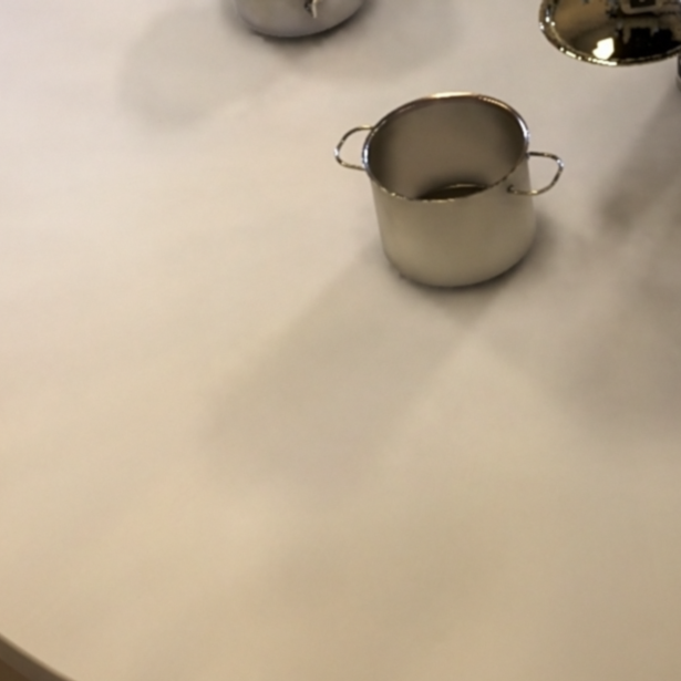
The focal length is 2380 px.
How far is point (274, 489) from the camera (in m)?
1.28
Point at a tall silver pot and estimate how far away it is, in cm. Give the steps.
Pixel: (433, 174)
Edge pixels: (417, 98), (505, 271)
Span in the image = sqrt((505 - 417)**2 + (271 - 98)**2) = 194 px
Physical span ~ 11.3 cm
Distance = focal length * physical span / span in the image = 2380 * 11.3 / 194 = 138.6 cm
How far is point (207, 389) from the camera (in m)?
1.34
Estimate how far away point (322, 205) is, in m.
1.43
